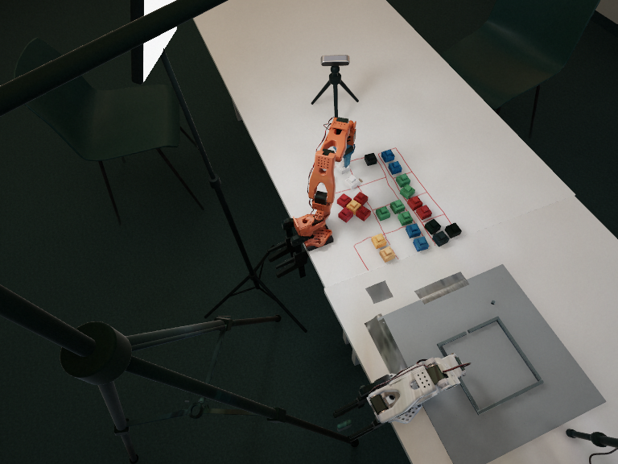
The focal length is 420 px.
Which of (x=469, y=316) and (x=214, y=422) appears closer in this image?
(x=469, y=316)

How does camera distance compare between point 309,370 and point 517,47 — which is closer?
point 309,370

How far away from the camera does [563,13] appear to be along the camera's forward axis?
183.2 cm

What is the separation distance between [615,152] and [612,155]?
0.108ft

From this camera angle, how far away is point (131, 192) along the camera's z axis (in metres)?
2.307

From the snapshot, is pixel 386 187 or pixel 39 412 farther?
pixel 39 412

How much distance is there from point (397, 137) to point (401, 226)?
354mm

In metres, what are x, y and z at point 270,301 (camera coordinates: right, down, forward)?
(-0.177, 0.322, 1.921)

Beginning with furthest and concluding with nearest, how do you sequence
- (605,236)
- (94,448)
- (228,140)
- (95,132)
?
(228,140) > (95,132) > (94,448) > (605,236)

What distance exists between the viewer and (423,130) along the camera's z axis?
140.5 cm

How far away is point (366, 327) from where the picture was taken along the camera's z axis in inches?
41.97

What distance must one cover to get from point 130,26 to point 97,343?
0.435 metres

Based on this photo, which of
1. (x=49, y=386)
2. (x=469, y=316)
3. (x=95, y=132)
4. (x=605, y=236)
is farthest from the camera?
(x=95, y=132)

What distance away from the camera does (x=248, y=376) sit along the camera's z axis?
175.2cm

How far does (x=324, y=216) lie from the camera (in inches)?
47.13

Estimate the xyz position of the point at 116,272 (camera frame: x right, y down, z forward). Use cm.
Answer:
(-95.1, 20.0, 204.9)

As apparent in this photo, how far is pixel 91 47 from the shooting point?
0.333 metres

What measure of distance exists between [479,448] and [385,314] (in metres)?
0.356

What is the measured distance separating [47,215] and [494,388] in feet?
7.553

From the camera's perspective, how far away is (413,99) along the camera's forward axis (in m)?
1.486

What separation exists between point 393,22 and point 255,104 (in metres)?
0.711

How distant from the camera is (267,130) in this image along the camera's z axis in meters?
1.449

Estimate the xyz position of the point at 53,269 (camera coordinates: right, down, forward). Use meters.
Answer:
(-1.280, 0.187, 2.080)
